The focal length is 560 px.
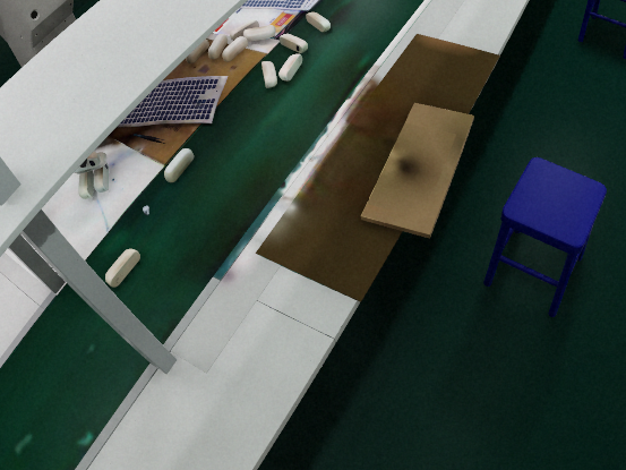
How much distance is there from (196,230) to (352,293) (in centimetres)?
43.6

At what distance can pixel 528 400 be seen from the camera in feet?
5.739

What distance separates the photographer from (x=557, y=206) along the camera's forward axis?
5.328 feet

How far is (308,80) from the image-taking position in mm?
1634

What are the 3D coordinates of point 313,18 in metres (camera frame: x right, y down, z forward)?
(-0.005, -0.712, 1.761)

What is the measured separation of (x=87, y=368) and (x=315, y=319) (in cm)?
54.3

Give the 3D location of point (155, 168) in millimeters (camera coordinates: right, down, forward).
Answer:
(-443, -181, 1530)

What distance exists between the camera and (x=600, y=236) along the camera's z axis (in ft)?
6.665

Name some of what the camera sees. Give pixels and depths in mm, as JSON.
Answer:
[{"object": "stool", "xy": [545, 216], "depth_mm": 1613}]

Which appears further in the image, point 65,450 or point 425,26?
point 425,26

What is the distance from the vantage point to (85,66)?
2.693ft

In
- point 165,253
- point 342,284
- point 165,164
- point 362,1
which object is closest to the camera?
point 342,284

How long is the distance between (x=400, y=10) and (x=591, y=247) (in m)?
1.167

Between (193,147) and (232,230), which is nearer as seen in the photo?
(232,230)

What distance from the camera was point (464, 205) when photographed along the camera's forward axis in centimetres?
222.7

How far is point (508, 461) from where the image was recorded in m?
1.650

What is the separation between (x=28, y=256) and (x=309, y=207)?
0.693 meters

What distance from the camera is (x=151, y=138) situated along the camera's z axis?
1.581m
